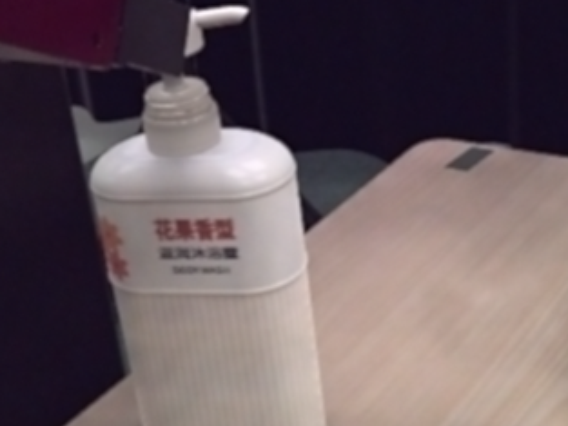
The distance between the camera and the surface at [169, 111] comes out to 54 centimetres.
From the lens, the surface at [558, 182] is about 87 centimetres away.
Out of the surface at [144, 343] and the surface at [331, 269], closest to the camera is the surface at [144, 343].
